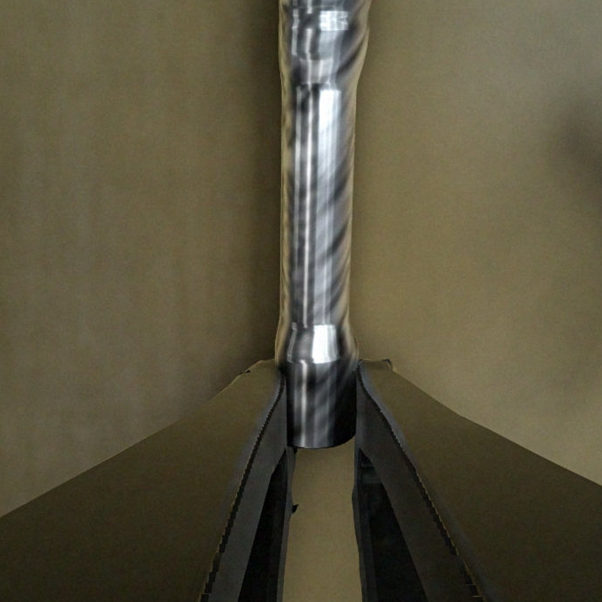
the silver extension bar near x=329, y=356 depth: 10 cm
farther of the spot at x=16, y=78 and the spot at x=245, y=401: The spot at x=16, y=78
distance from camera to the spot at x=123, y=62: 11 cm
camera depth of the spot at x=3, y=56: 11 cm
